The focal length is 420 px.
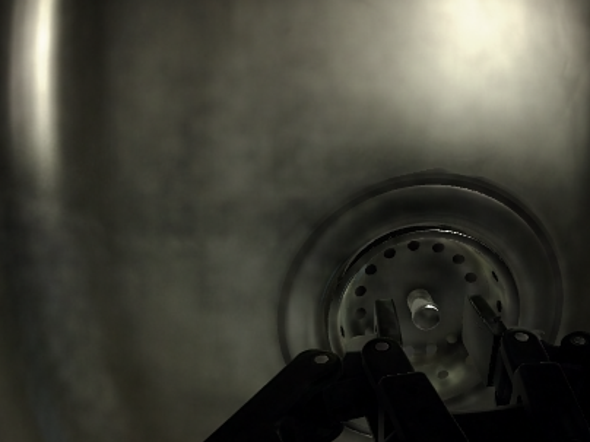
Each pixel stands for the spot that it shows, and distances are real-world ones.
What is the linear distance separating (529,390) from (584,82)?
0.380ft

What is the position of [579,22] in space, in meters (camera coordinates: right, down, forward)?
(0.103, -0.077, 0.121)

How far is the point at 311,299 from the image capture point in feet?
0.527

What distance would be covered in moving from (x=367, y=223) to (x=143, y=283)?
0.091 m

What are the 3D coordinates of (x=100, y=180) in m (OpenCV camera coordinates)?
(-0.076, -0.017, 0.155)

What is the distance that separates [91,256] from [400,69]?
5.47 inches

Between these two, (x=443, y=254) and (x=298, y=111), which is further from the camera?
(x=443, y=254)

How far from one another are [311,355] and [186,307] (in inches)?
2.63

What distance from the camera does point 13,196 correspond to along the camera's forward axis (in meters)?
0.145

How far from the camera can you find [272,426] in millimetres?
87

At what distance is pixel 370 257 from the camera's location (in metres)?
0.158

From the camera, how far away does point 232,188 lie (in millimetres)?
151

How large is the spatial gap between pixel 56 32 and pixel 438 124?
0.150 meters

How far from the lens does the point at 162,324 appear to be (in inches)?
6.58

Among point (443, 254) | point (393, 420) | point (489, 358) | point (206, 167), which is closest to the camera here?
point (393, 420)

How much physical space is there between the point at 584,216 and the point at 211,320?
0.155 m

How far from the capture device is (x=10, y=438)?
137 millimetres

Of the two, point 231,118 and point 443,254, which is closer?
point 231,118

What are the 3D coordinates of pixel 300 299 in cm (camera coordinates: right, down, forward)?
(0.2, 3.0, 16.1)

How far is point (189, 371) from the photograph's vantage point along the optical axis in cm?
17.2

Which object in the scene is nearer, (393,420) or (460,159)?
(393,420)

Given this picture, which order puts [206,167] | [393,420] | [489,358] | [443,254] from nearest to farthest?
[393,420] < [489,358] < [206,167] < [443,254]

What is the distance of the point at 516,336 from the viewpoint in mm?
115
